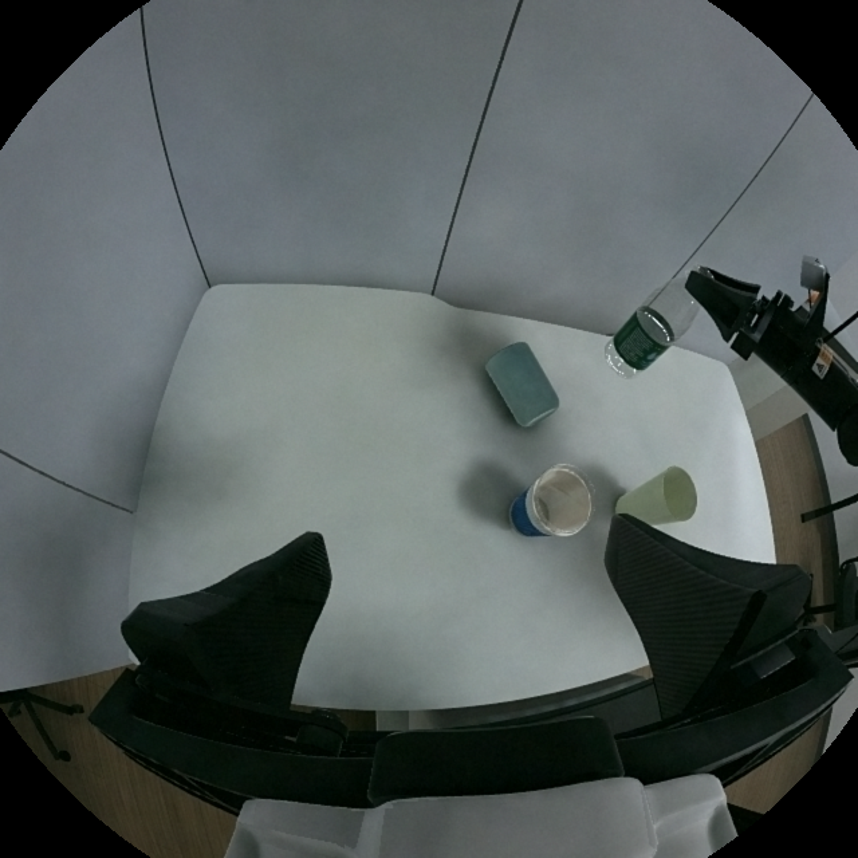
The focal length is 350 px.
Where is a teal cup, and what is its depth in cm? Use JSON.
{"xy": [522, 393], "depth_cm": 44.7}
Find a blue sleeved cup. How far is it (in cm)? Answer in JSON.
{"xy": [526, 508], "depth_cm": 37.4}
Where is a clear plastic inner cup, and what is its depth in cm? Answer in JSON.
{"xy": [571, 499], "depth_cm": 39.3}
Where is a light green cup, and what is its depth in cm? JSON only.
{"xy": [648, 499], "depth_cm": 38.8}
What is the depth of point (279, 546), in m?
0.38
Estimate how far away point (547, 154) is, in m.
0.32
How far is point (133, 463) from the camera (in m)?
0.34
